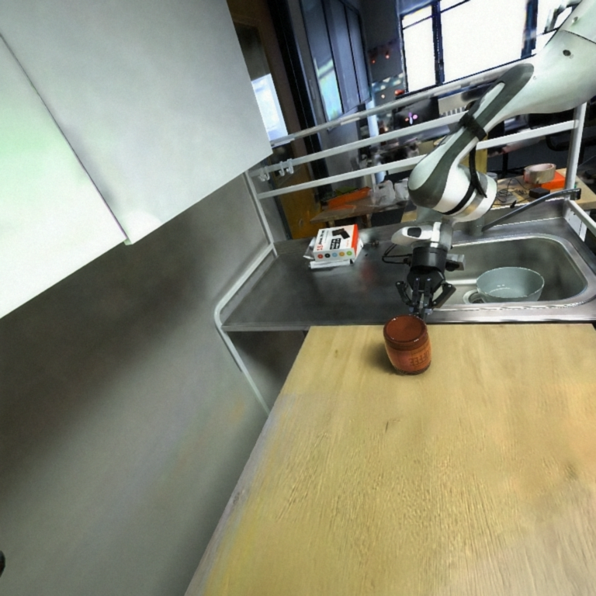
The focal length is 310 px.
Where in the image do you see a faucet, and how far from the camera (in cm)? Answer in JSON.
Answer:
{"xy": [573, 192], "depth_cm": 85.3}

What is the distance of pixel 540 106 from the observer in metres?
0.487

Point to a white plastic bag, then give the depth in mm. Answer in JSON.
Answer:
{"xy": [384, 195], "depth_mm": 1750}

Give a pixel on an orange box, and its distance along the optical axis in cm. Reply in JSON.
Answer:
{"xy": [353, 197], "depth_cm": 199.0}

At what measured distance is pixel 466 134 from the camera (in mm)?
531

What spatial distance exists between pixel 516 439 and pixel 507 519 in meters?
0.129

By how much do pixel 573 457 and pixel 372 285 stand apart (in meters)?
0.649

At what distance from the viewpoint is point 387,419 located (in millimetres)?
603

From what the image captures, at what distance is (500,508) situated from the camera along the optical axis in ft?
1.436

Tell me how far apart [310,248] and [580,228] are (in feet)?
3.219

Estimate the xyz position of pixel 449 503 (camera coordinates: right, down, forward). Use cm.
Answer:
(22.9, 31.0, 46.1)

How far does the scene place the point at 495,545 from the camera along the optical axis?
16.05 inches

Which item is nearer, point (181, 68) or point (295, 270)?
point (181, 68)

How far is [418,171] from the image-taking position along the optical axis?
605 millimetres

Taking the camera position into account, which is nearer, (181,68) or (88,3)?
(88,3)

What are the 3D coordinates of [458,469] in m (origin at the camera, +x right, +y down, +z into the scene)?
(0.260, 0.278, 0.494)

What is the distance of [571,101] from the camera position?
18.71 inches

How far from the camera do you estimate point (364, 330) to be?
33.13 inches

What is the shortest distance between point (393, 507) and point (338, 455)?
0.403 feet

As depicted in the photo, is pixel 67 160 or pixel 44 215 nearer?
pixel 44 215

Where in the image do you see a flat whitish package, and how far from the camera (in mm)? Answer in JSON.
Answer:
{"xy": [308, 264], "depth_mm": 1256}
